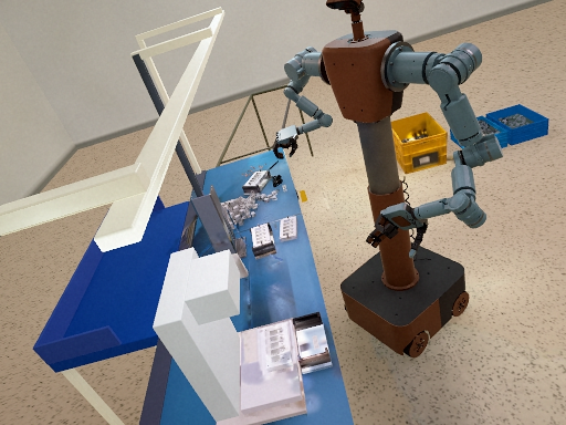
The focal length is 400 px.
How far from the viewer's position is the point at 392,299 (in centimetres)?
204.4

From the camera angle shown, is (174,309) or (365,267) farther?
(365,267)

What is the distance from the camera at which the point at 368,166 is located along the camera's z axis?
5.747ft

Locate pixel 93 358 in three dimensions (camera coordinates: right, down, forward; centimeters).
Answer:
(-71.8, 55.1, 153.4)

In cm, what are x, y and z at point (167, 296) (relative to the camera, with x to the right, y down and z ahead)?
(-28.7, 20.7, 100.6)

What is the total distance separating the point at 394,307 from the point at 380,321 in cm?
9.7

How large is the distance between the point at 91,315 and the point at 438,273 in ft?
5.460

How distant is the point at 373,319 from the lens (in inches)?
80.85

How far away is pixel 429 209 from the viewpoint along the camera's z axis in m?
1.253

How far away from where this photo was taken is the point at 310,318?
132.4 centimetres

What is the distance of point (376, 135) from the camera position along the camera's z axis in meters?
1.642

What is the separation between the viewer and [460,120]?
1256 millimetres

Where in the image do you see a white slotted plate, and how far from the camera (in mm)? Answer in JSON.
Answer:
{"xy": [287, 232], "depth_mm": 1794}

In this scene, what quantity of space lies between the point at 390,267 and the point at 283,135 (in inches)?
34.13

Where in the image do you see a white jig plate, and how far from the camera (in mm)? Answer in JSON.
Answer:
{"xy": [258, 235], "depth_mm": 1787}

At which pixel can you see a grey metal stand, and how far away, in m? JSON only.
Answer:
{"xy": [222, 236], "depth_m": 1.717}

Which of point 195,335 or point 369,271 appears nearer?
point 195,335

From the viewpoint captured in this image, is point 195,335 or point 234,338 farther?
point 234,338

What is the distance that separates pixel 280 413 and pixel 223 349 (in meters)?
0.232

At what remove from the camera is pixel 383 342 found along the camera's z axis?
82.86 inches

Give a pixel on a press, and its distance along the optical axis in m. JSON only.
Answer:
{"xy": [217, 364], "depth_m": 1.074}
